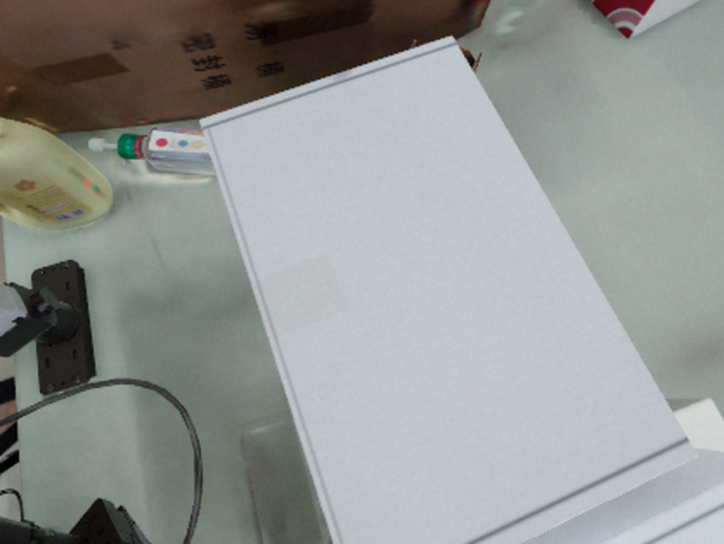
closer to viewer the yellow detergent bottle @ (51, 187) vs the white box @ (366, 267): the white box
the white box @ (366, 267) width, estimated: 0.227m
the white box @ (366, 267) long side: 0.354m
